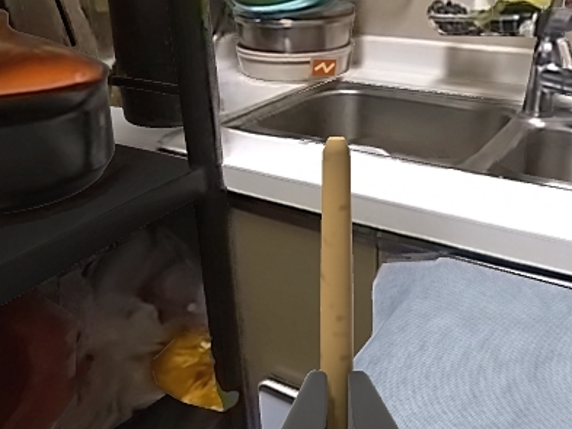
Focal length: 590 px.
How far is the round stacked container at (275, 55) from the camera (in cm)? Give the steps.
Real size: about 23.6 cm
Opposite edges: (234, 45), (353, 40)
Size in pixels = sqrt((353 - 234)^2 + (45 - 40)^2) = 119 px
Distance = focal length * real size / size in pixels = 590 * 23.6 / 119 = 117.0 cm
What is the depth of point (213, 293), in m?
0.81
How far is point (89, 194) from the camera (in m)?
0.67
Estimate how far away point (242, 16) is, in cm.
111.2
